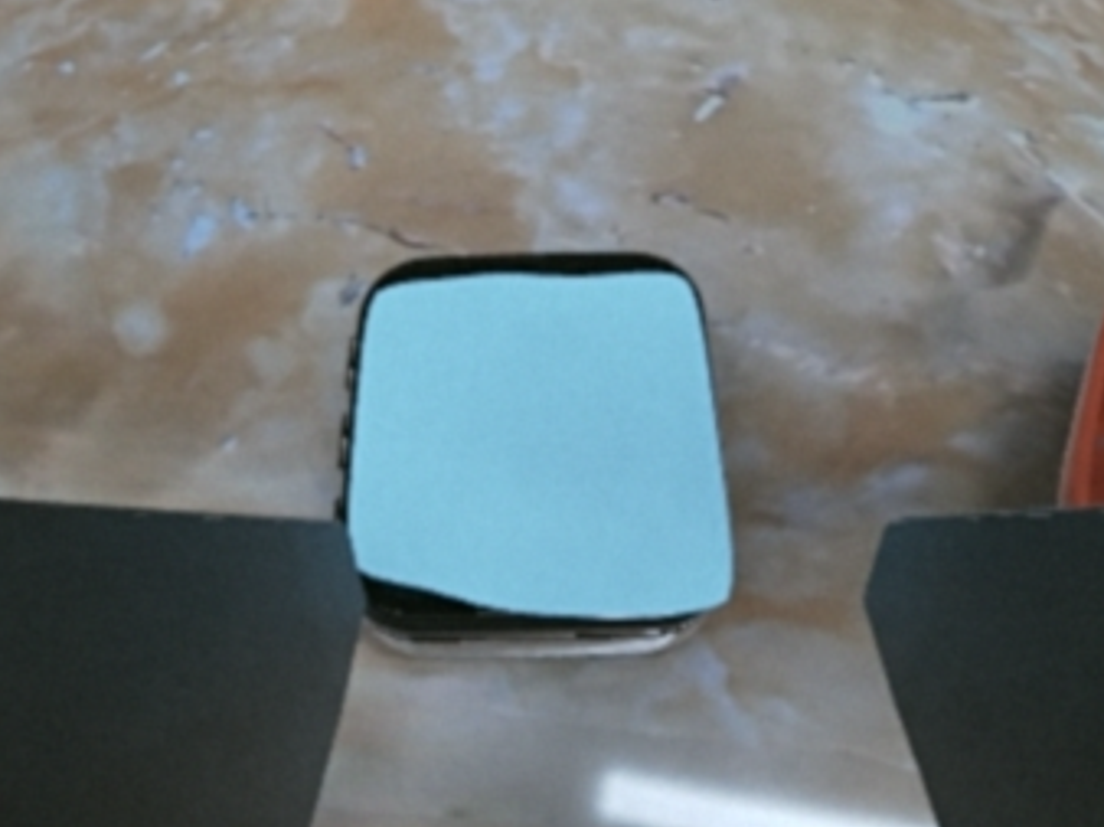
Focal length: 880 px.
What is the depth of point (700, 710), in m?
0.151
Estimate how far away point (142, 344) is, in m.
0.182
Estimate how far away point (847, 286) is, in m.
0.188
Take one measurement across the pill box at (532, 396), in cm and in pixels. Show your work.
True size ≈ 7.4 cm
Endpoints: (532, 251), (532, 656)
Size in the image = 656 − 251 = 405 px
